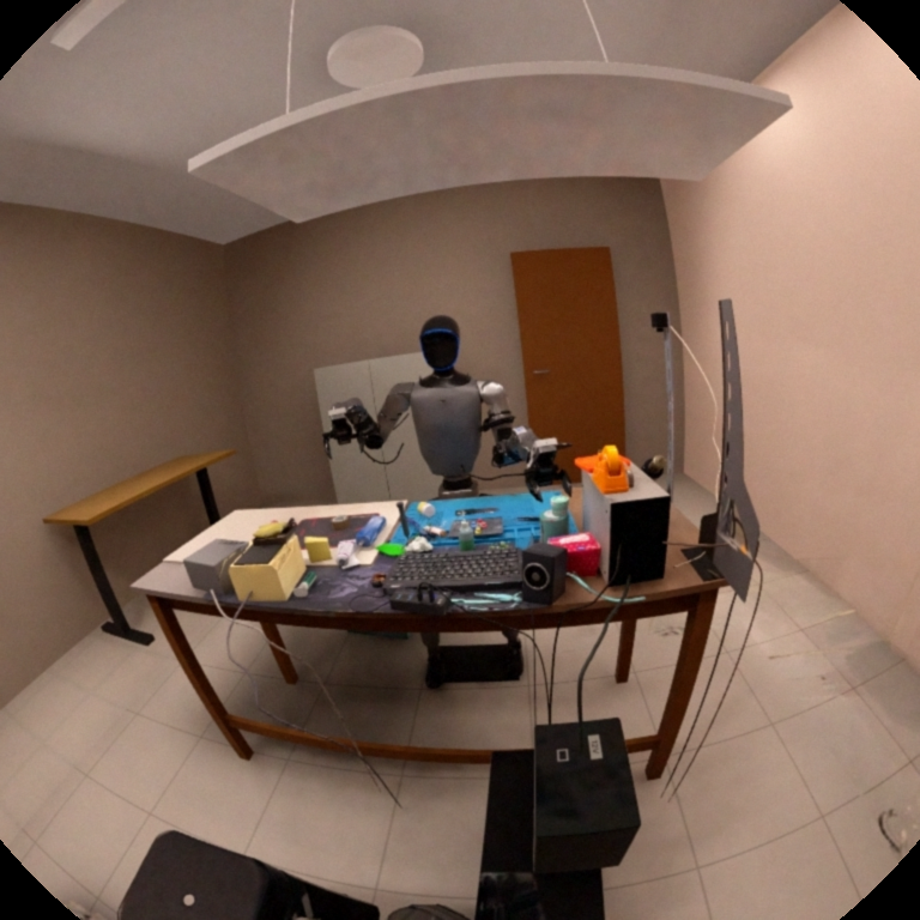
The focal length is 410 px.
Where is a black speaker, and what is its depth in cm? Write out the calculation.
Position in the image: (536, 568)
Edges: (545, 542), (545, 604)
Apparent span = 604 - 542 = 62 px
Actual span ≈ 10.8 cm
Distance = focal length × actual span / apparent span = 410 × 10.8 / 62 = 71.4 cm
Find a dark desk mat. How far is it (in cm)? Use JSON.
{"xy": [333, 593], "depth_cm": 76.9}
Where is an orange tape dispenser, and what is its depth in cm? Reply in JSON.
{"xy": [605, 468], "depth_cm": 67.2}
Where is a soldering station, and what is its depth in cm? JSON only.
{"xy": [265, 576], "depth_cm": 73.2}
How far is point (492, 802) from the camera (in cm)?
56.6
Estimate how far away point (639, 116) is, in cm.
43.3
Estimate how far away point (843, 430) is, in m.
1.275
